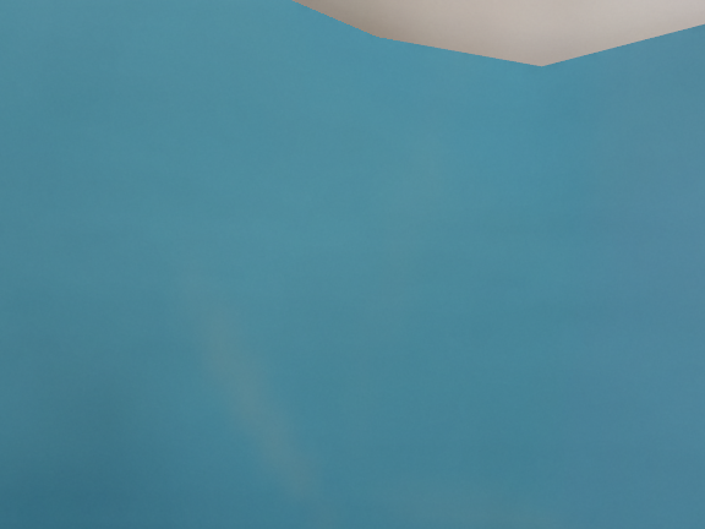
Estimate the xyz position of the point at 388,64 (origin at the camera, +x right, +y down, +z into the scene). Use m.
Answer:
(0.001, -0.008, 0.033)

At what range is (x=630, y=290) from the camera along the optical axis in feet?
0.111

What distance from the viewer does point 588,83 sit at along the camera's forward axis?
0.107ft

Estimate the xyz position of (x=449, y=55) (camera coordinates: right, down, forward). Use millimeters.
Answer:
(4, -8, 33)

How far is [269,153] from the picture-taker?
1.31 inches

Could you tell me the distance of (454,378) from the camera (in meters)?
0.035

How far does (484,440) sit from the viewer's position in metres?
0.036

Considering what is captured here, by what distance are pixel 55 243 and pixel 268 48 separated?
0.012m

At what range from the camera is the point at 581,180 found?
0.033 metres

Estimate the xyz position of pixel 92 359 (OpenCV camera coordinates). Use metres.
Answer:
(-0.011, 0.004, 0.035)

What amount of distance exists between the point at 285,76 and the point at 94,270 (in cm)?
1.1

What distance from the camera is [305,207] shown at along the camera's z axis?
0.110 ft

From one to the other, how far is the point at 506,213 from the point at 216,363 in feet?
0.045

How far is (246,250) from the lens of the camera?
3.4 centimetres

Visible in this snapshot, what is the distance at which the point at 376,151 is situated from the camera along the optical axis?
33 millimetres
